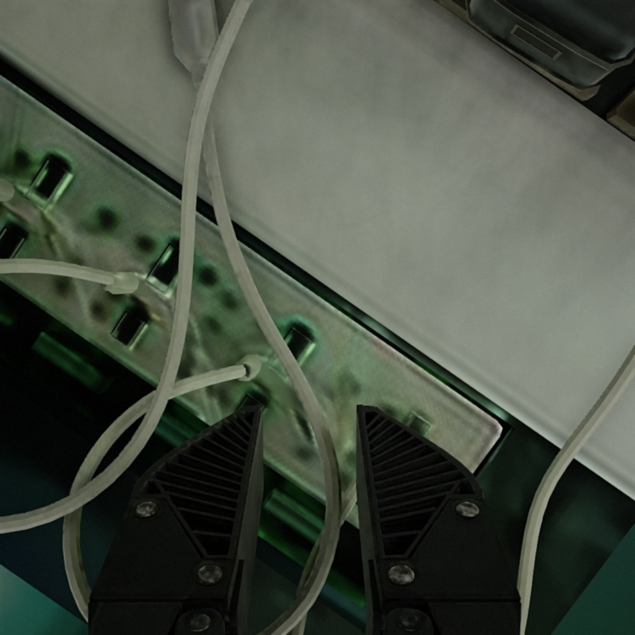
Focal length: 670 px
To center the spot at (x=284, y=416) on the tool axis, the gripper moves 15 millimeters to the left and 18 millimeters down.
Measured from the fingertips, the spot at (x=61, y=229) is 124 millimeters away.
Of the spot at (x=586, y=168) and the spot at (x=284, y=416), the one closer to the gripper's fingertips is the spot at (x=284, y=416).
